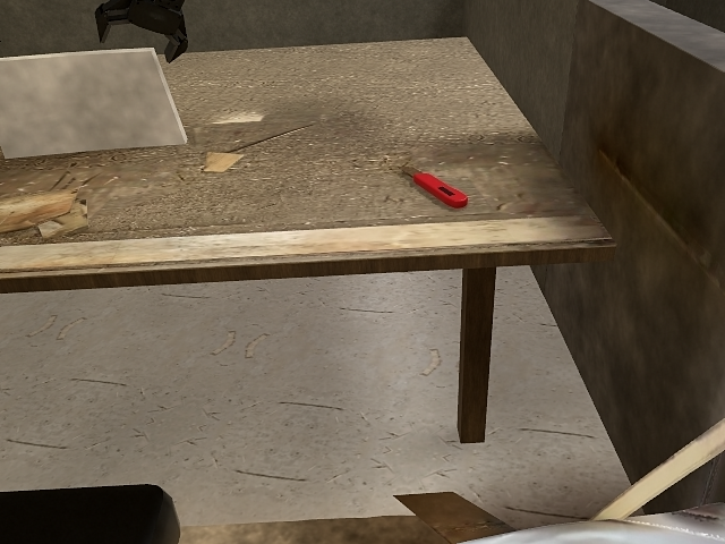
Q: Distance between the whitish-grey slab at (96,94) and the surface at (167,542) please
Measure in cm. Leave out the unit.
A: 78.4
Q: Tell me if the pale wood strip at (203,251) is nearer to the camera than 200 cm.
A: yep
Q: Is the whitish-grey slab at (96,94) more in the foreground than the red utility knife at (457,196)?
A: nope
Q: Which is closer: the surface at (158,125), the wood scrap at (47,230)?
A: wood scrap at (47,230)
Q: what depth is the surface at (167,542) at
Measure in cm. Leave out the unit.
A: 107.5
